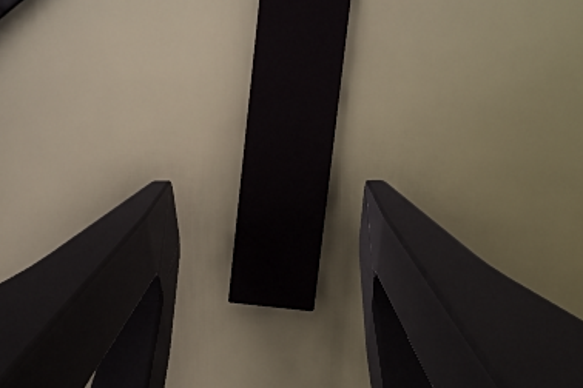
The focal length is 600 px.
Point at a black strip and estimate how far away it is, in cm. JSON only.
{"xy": [269, 253], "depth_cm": 10.2}
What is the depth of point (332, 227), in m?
0.103
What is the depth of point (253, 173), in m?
0.101
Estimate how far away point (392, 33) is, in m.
0.100
